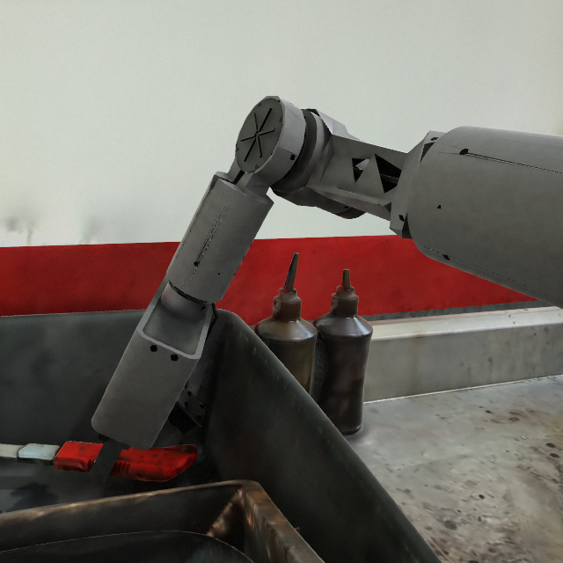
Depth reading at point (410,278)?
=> 699 millimeters
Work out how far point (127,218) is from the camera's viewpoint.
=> 555 millimeters
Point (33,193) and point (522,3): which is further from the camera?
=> point (522,3)
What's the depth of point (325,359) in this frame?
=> 568 millimeters
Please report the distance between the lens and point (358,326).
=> 564 millimeters
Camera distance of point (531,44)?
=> 673 millimeters
